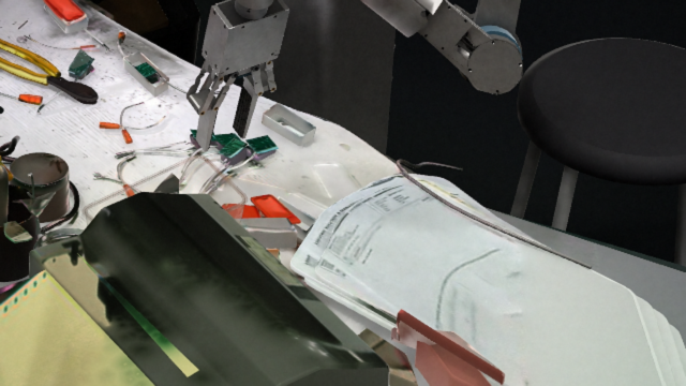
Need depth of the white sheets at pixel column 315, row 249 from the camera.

Its depth is about 9.9 ft.

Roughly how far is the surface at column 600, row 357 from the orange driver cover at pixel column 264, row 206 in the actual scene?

1.5 ft

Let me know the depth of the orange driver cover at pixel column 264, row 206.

10.1 ft, roughly.

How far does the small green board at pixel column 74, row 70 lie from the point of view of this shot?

Looks like 10.9 ft.

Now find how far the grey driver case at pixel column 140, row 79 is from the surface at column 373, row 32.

I'd say 1.1 ft.

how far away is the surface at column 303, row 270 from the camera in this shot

9.8 ft or so.

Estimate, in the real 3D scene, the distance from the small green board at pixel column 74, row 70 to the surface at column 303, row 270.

Best guess: 1.7 ft.

